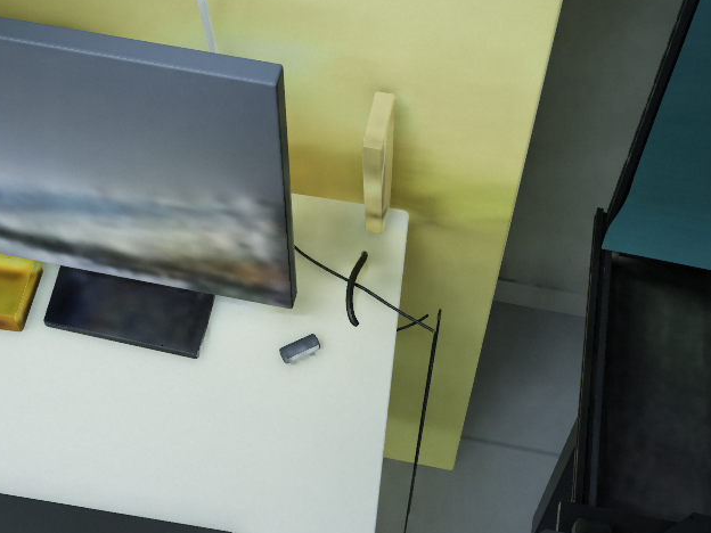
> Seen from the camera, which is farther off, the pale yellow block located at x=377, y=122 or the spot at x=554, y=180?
the spot at x=554, y=180
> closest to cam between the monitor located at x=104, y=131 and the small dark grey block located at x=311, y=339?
the monitor
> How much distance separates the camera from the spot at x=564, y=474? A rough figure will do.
approximately 1.4 m
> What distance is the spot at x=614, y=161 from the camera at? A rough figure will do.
approximately 1.6 m
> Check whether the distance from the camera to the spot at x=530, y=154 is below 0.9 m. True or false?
false
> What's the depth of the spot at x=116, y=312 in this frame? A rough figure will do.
approximately 1.1 m
